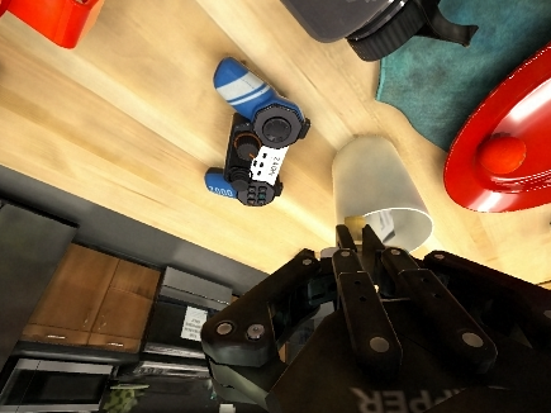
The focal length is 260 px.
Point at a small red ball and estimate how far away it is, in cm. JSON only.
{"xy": [492, 158], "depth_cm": 29.3}
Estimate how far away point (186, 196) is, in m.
0.36
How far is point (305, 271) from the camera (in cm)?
10.9
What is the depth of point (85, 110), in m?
0.26
